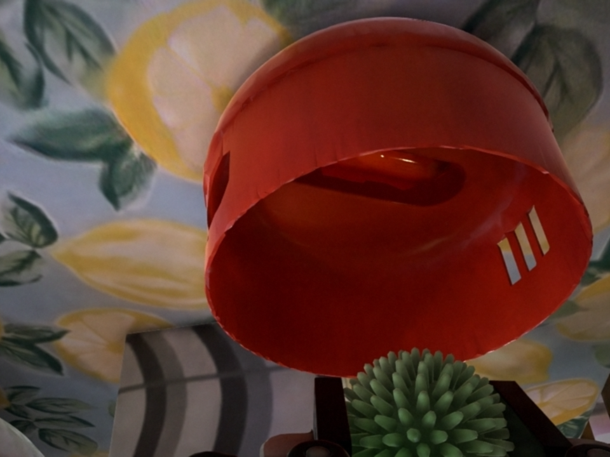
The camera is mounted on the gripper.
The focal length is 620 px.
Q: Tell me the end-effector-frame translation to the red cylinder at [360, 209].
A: Left 0.5 centimeters, up 4.4 centimeters and forward 8.5 centimeters.
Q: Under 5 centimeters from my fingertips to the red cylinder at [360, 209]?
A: No.
